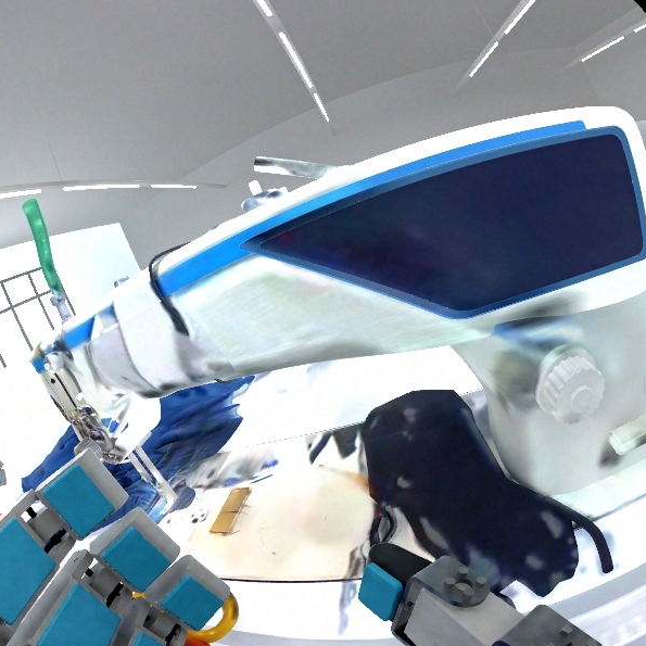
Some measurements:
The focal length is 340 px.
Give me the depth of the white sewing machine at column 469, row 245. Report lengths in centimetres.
Around 12.9 cm
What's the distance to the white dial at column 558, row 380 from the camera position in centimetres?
Around 12.9 cm
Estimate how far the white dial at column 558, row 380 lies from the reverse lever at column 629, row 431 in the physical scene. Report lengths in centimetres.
Around 7.0 cm
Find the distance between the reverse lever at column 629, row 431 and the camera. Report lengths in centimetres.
Around 12.6 cm
